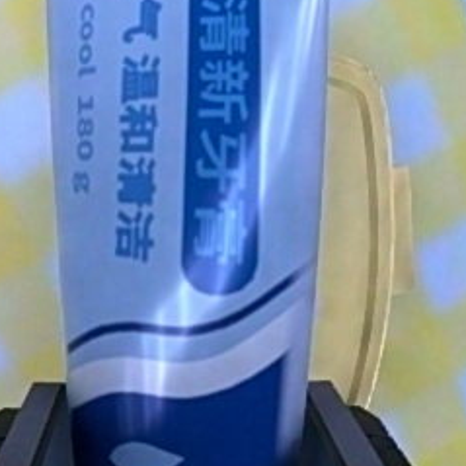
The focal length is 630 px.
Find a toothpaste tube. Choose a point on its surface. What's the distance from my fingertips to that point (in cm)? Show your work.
Where the fingertips would meet: at (182, 445), depth ~ 10.5 cm
Toothpaste tube: at (197, 110), depth ~ 8.4 cm
Forward = object depth - fingertip depth = 8.4 - 10.5 = -2.1 cm
Right of the fingertips ~ 0.1 cm
Down from the fingertips ~ -5.3 cm
Distance = sqrt(forward**2 + right**2 + down**2) = sqrt((-2.1)**2 + 0.1**2 + (-5.3)**2) = 5.7 cm
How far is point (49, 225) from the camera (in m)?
0.196
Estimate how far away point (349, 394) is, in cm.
13.9
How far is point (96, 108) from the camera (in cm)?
8.9
